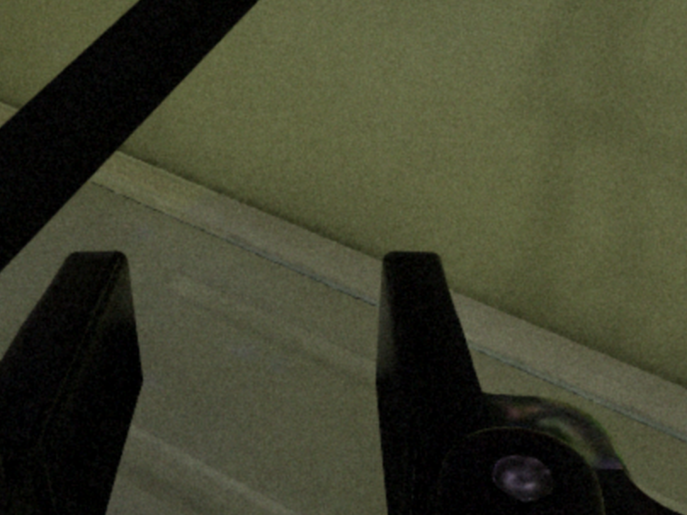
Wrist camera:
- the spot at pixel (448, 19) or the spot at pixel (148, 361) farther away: the spot at pixel (448, 19)
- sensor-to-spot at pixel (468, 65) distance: 30.7 inches
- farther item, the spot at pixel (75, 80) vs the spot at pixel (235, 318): the spot at pixel (235, 318)
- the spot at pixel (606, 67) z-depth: 28.8 inches
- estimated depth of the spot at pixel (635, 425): 27.9 inches
